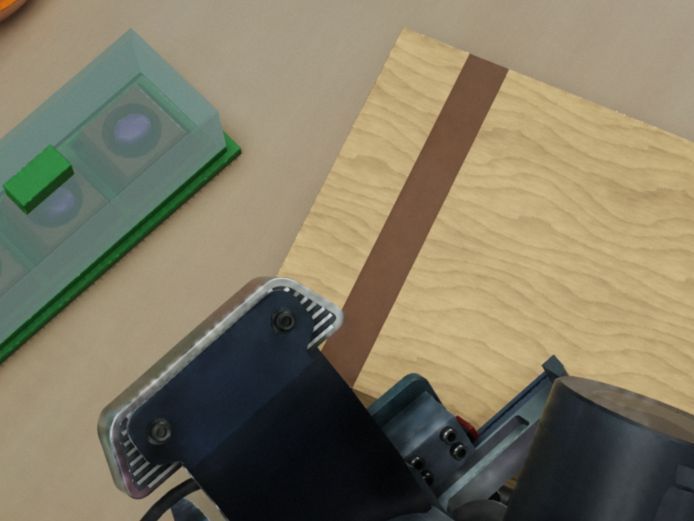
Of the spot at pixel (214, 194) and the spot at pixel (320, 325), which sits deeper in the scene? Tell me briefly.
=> The spot at pixel (214, 194), by depth.
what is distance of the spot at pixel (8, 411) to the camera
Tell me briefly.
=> It's roughly 1.033 metres from the lens.
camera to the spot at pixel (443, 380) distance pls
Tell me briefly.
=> Close to 0.958 metres.
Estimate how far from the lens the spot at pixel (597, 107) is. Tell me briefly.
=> About 0.995 metres.
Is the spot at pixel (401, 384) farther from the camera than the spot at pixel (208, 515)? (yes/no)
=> No
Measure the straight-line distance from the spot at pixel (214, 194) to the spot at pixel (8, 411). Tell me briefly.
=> 0.117 metres or so.
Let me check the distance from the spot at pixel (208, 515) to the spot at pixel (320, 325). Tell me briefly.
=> Roughly 0.261 metres in a straight line.
